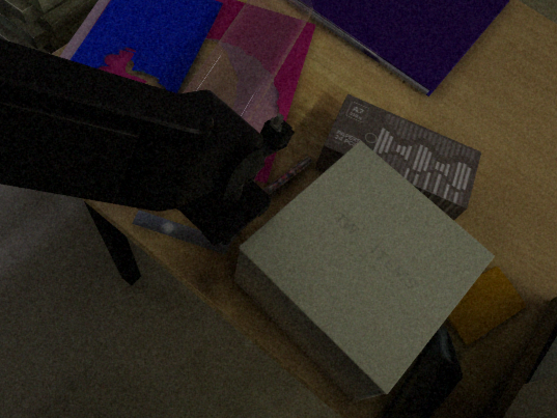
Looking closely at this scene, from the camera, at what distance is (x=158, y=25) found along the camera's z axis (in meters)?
0.698

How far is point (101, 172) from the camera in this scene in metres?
0.309

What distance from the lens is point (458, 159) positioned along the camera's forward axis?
0.600m

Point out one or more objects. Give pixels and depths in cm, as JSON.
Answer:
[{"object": "blue glitter sheet", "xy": [178, 35], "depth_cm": 69.4}, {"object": "pale pink card sheet", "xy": [74, 45], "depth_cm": 66.3}, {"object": "clear plastic sleeve", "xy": [263, 52], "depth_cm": 63.4}, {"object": "white box", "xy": [356, 279], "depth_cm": 45.7}]

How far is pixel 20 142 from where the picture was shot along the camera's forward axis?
280 millimetres

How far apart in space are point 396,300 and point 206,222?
0.197 m

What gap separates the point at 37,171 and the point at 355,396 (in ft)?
1.221

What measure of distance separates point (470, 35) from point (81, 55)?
0.601 meters

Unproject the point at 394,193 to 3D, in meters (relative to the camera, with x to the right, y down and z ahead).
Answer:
(0.125, -0.017, 0.508)

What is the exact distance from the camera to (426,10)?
2.574ft

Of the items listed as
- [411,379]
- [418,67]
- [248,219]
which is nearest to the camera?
[248,219]

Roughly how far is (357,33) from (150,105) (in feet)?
1.700

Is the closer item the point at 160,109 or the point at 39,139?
the point at 39,139

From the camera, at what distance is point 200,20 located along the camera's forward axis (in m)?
0.714

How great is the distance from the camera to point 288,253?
1.508ft

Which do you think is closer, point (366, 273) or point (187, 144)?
point (187, 144)

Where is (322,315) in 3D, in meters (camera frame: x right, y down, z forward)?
(0.040, 0.099, 0.437)

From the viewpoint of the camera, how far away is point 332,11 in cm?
75.1
